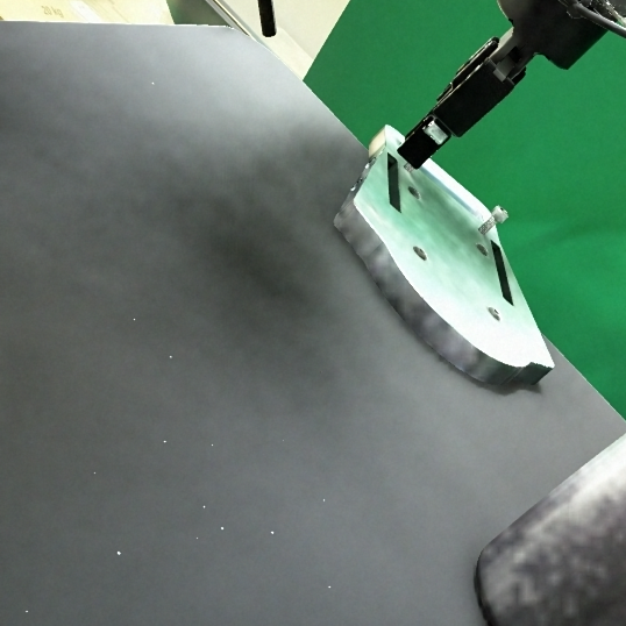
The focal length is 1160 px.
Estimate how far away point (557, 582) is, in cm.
51.5
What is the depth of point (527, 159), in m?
1.140
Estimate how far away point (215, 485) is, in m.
0.459
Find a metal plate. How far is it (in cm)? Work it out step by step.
Pixel: (440, 267)
Opposite edges: (364, 169), (542, 378)
Apparent span = √((542 - 364)² + (378 - 169)²) = 275 px
Physical span ≈ 19.0 cm
Distance = focal length · physical span / apparent span = 1160 · 19.0 / 275 = 80.1 cm
